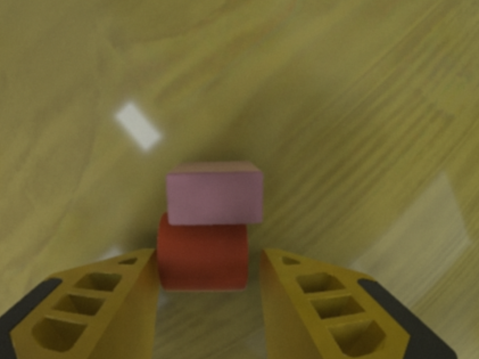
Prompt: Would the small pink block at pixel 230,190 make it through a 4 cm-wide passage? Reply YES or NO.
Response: YES

